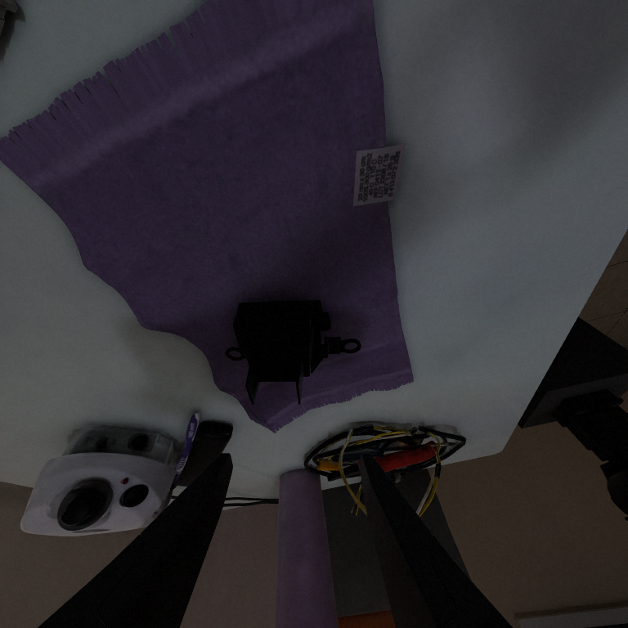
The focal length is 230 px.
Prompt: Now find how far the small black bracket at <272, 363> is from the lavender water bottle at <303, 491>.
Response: Roughly 39 cm in a straight line.

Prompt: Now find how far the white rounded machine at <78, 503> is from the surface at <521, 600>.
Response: Roughly 187 cm in a straight line.

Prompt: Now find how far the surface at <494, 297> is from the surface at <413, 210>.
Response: Roughly 12 cm in a straight line.

